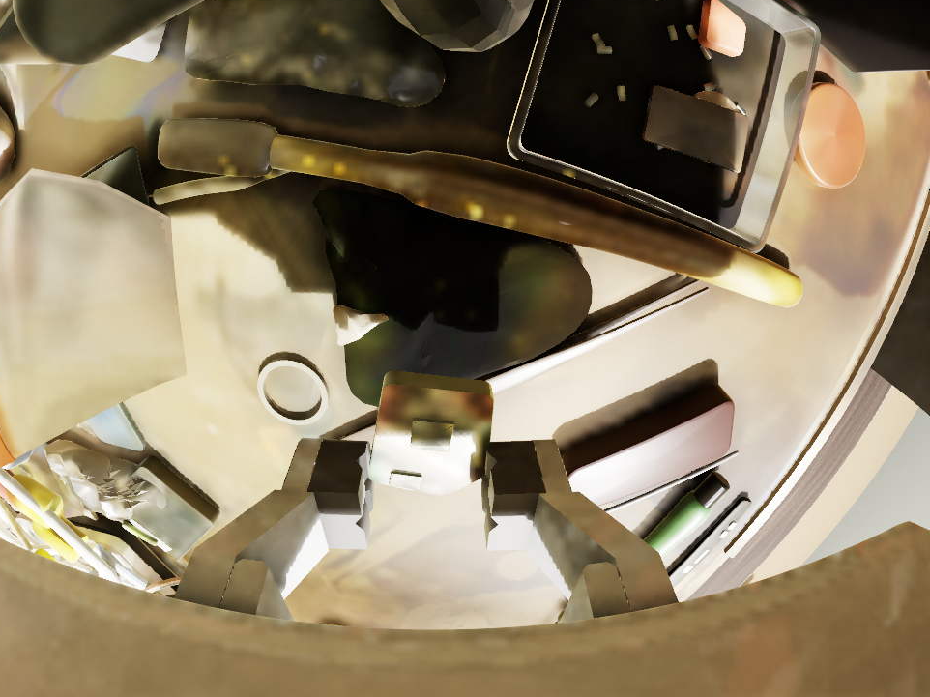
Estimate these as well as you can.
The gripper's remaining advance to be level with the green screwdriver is 2.1 centimeters.
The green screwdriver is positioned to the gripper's right.
